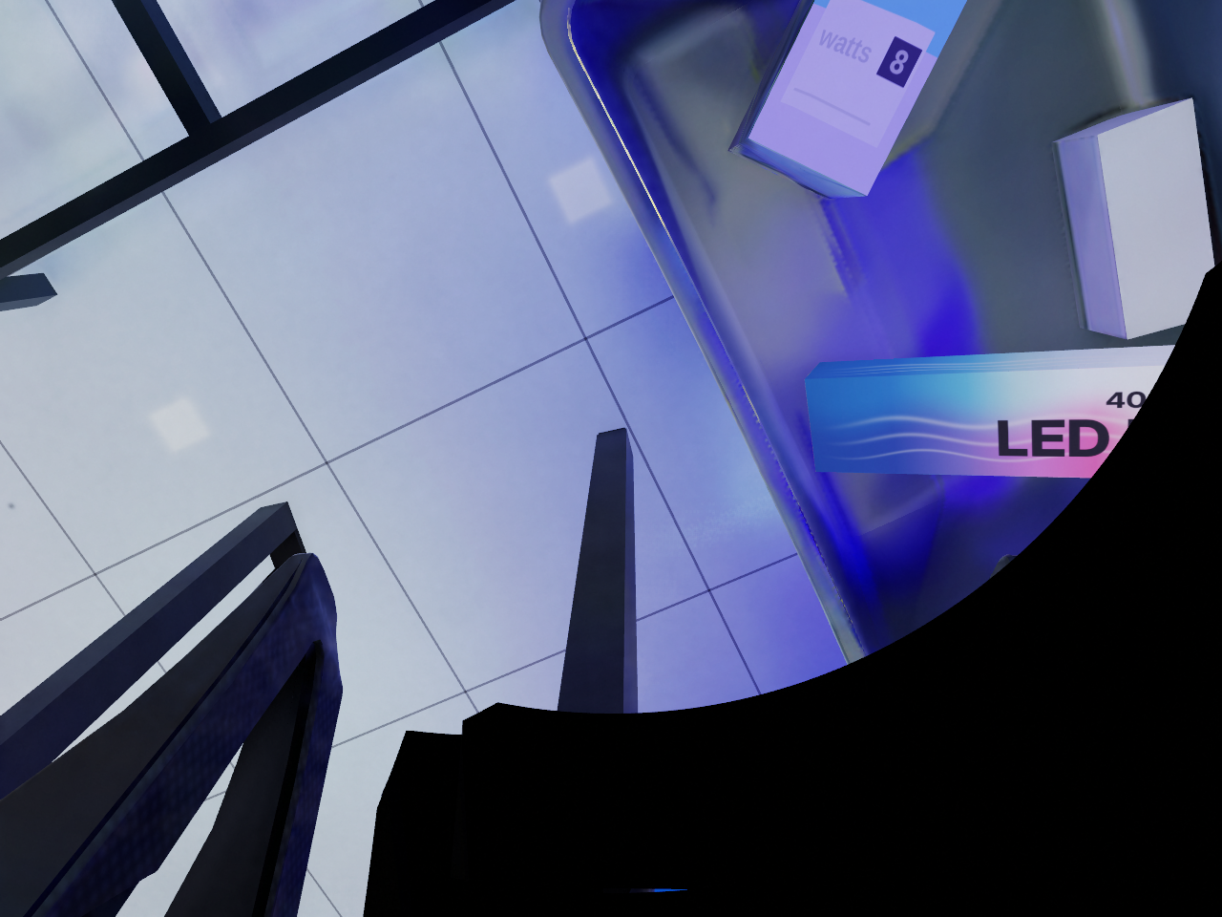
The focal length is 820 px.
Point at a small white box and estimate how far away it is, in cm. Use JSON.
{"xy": [1105, 200], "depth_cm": 54.4}
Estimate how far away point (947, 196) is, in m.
0.60
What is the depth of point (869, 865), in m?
0.02
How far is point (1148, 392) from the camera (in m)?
0.50
